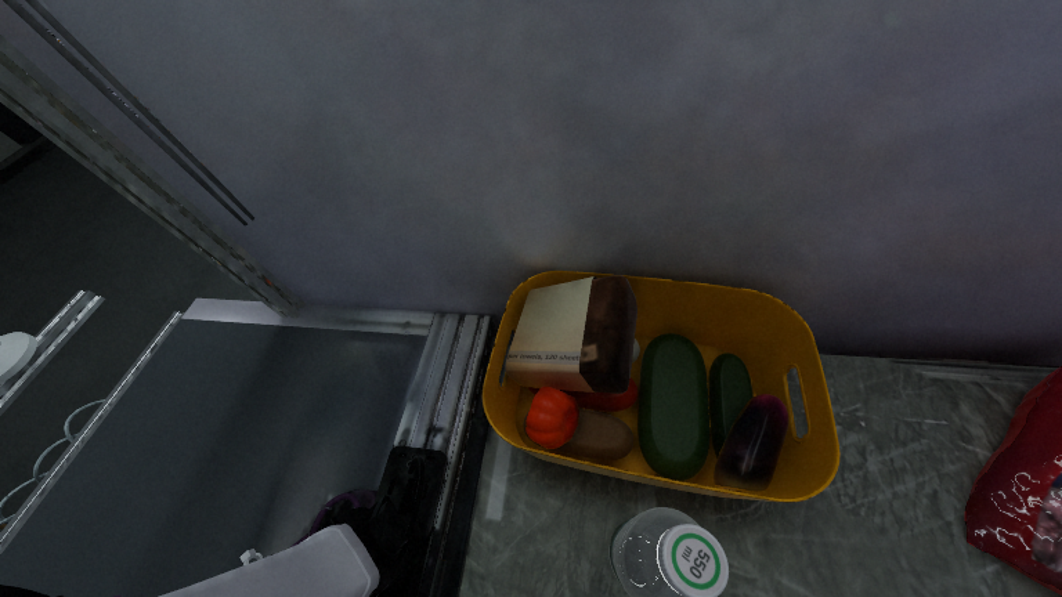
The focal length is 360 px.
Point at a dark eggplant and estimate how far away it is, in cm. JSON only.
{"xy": [744, 445], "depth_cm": 33.7}
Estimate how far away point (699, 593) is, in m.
0.175
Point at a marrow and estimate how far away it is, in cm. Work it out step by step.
Position in the image: (667, 413)
Edges: (637, 406), (709, 406)
Size in the image = 709 - 637 = 72 px
Actual size ≈ 7.8 cm
Distance = focal length · actual size / size in the image = 360 · 7.8 / 72 = 39.0 cm
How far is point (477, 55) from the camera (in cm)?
25.2
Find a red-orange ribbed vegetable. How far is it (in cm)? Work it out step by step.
Position in the image: (559, 429)
Edges: (539, 444), (565, 392)
Size in the image = √((565 - 539)² + (444 - 392)²) = 58 px
Actual size ≈ 6.0 cm
Distance = focal length · actual size / size in the image = 360 · 6.0 / 58 = 37.2 cm
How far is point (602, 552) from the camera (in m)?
0.375
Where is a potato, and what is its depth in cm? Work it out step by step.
Position in the image: (600, 438)
Edges: (589, 458), (598, 411)
Size in the image = √((598 - 589)² + (458 - 411)²) = 48 px
Actual size ≈ 5.1 cm
Distance = focal length · actual size / size in the image = 360 · 5.1 / 48 = 38.2 cm
